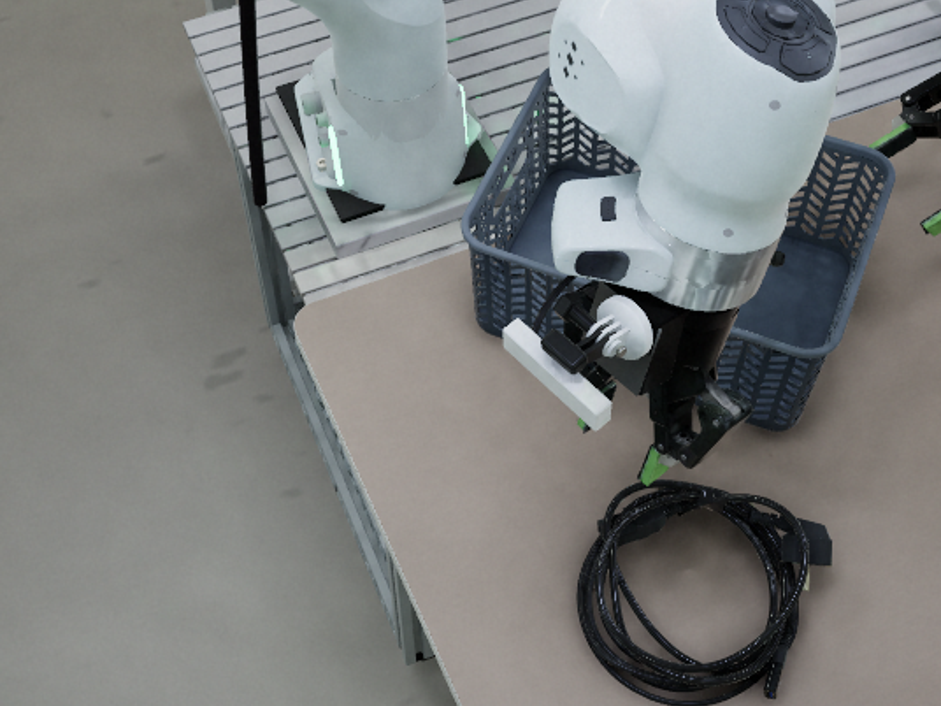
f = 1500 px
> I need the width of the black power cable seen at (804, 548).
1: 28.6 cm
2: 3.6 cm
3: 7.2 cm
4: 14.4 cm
4
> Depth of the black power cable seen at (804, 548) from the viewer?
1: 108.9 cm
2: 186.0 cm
1
